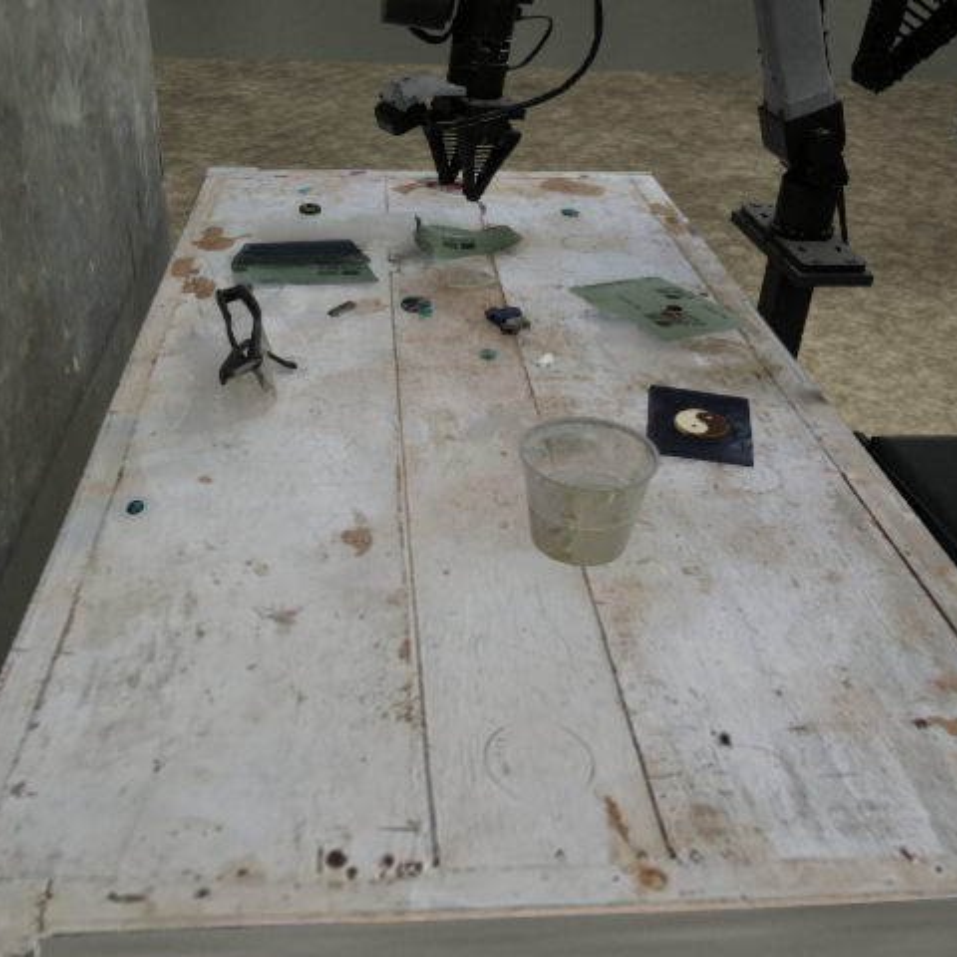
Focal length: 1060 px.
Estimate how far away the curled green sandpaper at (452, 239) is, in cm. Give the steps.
Real span ≈ 10.3 cm
Opposite edges: (415, 236), (510, 246)
Apparent span = √((510 − 415)² + (246 − 236)²) = 96 px
Depth = focal length × real span ÷ apparent span = 1060 × 10.3 ÷ 96 = 113.7 cm
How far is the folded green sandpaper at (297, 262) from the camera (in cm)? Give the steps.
Real span ≈ 14.5 cm
Opposite edges: (231, 262), (370, 262)
Apparent span = 370 − 231 = 139 px
Depth = focal length × real span ÷ apparent span = 1060 × 14.5 ÷ 139 = 110.6 cm
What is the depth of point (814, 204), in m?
1.127
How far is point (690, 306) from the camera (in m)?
1.028
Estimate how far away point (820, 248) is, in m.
1.131
